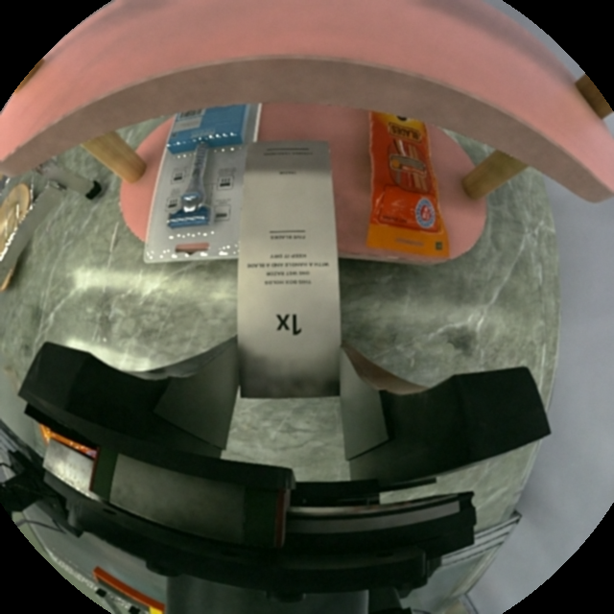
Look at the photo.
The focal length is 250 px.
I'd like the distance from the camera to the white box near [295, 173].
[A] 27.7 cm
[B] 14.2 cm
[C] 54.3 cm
B
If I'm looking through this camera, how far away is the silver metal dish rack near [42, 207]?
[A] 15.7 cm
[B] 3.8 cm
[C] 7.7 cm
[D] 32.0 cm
A
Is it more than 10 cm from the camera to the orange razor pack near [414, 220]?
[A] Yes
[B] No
A
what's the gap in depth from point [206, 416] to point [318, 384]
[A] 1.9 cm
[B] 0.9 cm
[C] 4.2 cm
C
